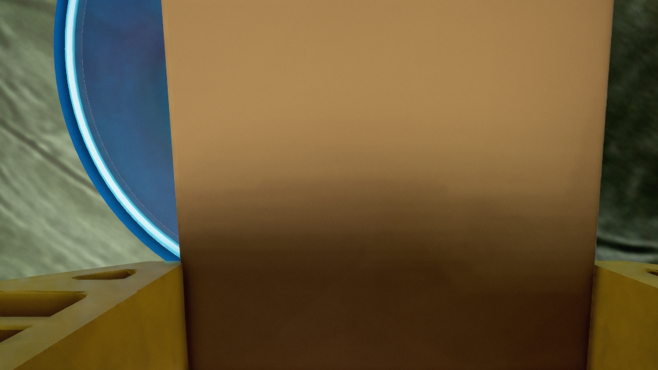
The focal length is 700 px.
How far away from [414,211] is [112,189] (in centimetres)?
7.2

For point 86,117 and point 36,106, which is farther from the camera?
point 36,106

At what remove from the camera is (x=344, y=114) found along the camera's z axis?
0.254 ft

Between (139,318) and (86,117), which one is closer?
(139,318)

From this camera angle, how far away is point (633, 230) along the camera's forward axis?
0.804 ft

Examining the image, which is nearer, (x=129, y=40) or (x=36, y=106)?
(x=129, y=40)

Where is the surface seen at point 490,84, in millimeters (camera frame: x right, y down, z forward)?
(17, -11, 76)

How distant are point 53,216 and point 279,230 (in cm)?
19.5

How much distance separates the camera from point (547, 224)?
0.261 ft

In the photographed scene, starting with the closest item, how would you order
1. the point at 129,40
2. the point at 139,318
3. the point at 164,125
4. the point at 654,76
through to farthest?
1. the point at 139,318
2. the point at 129,40
3. the point at 164,125
4. the point at 654,76

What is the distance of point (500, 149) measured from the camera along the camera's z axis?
78 millimetres

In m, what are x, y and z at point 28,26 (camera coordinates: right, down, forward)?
(-0.104, -0.055, 0.244)

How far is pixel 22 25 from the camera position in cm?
24.4

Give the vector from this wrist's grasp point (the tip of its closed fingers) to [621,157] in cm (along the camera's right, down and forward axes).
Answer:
(9.4, -2.5, 15.2)

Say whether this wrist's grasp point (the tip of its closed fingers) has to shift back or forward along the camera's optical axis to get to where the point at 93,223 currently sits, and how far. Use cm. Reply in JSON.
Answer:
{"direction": "forward", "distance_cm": 16.2}

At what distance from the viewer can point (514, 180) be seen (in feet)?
0.257

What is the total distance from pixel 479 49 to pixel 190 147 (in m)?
0.033

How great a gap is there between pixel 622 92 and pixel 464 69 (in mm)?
185

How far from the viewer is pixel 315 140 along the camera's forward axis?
78mm

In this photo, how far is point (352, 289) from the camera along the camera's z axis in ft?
0.270

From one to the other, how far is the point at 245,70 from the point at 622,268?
1.86 inches

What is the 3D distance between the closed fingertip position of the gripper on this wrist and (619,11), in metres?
0.187

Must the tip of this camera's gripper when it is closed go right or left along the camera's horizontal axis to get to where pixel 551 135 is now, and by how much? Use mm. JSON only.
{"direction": "right", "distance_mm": 18}

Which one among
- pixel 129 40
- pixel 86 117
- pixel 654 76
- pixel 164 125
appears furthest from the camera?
pixel 654 76

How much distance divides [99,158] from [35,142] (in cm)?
13.3

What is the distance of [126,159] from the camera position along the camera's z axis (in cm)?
15.1

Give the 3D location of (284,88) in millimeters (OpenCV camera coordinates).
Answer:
(-5, -11, 77)
